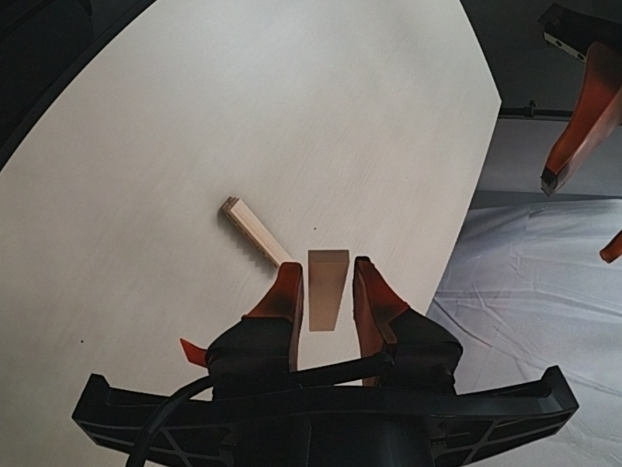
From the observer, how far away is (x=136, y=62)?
0.291m

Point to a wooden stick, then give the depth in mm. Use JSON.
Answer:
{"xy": [324, 295], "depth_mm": 179}

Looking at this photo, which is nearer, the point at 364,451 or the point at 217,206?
the point at 364,451

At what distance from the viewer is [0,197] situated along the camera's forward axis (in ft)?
0.751

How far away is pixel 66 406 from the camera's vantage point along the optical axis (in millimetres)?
282

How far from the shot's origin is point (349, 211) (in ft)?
1.681

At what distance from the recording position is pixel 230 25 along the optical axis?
1.143ft

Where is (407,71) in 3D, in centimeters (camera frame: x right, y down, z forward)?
(16.7, -27.8, 56.9)

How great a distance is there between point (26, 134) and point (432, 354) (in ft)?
1.141

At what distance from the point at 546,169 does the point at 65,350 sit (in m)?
0.393

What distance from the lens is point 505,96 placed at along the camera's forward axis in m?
1.094

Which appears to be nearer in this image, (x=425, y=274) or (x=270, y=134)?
(x=270, y=134)

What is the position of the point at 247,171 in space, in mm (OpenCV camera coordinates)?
(-70, -68, 394)

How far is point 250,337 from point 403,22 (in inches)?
24.64

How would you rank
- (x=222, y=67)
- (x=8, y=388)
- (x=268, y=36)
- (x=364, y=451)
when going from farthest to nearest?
(x=268, y=36)
(x=222, y=67)
(x=8, y=388)
(x=364, y=451)

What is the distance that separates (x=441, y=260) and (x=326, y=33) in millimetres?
500

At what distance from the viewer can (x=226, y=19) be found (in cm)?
34.4

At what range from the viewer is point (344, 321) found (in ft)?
1.767
